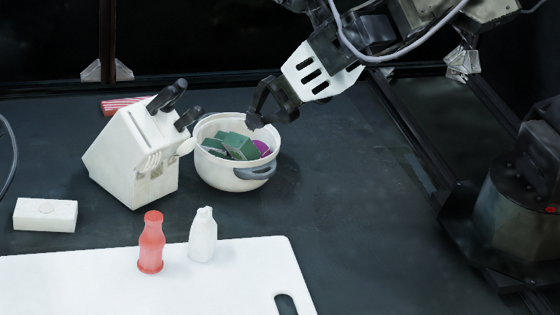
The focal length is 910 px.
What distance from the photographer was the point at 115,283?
3.334 feet

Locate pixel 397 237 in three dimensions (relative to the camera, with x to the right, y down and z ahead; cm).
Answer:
(14.9, 10.1, 115.3)

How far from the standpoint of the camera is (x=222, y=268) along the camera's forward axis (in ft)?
3.466

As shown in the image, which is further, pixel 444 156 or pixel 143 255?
pixel 444 156

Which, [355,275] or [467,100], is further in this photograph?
[467,100]

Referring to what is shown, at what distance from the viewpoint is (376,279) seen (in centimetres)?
108.3

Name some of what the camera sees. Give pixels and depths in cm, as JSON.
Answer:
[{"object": "red bottle", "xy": [154, 243], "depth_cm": 101.0}, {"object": "white spoon", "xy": [184, 151], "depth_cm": 109.4}, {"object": "black handled knife", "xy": [196, 112], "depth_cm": 105.3}, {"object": "white bottle", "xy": [201, 252], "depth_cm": 104.9}]

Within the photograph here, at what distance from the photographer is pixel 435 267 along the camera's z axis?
3.651 feet

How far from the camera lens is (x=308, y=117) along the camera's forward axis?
1.360m

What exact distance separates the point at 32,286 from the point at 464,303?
0.494m

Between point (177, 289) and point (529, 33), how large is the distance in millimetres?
691

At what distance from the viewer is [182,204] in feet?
3.790

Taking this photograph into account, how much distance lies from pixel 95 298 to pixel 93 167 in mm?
217

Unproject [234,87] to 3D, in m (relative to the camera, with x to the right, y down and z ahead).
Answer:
(-0.071, -0.108, 1.406)

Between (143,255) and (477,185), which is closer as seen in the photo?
(143,255)

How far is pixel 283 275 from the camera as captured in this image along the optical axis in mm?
1059

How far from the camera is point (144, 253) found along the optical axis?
101.9cm

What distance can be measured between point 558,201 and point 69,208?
0.584 m
